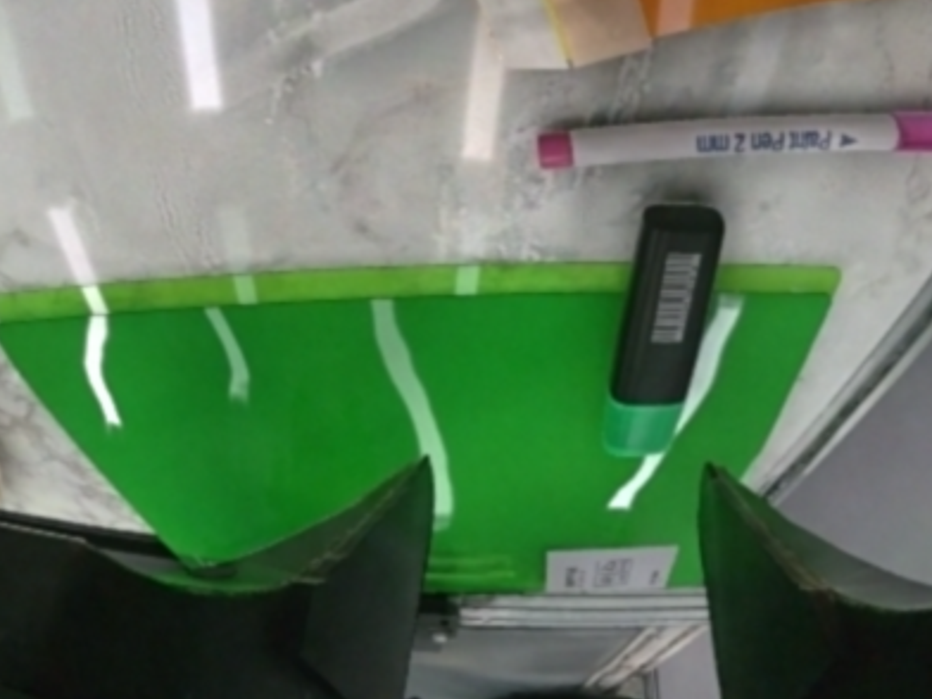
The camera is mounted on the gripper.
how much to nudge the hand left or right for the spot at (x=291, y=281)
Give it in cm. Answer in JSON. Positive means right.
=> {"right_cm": -8.6}
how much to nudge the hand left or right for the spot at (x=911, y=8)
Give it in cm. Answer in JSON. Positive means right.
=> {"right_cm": 8.2}
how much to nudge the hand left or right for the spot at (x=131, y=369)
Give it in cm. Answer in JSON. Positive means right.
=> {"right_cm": -16.4}
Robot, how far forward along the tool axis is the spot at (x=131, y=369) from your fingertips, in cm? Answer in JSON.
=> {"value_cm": 6.2}
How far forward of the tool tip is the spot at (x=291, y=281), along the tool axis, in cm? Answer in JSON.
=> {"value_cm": 6.8}
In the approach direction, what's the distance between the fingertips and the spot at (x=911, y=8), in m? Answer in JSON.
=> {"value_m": 0.075}
